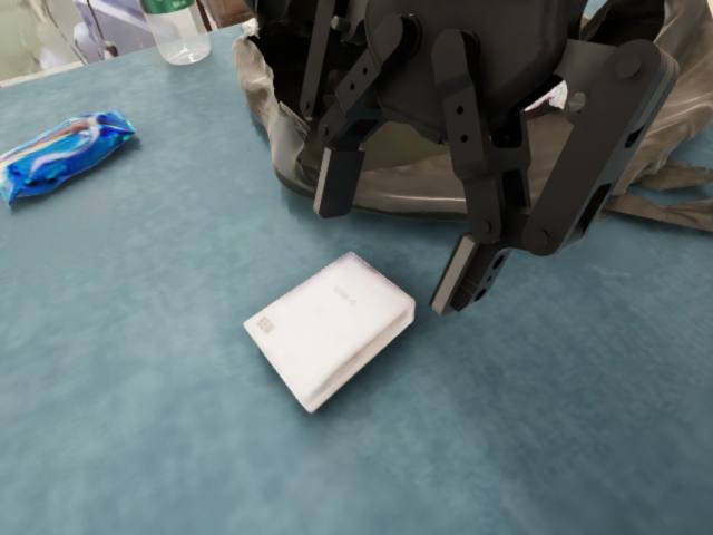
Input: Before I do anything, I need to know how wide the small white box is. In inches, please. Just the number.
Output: 3.0
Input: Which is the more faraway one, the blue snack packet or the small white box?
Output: blue snack packet
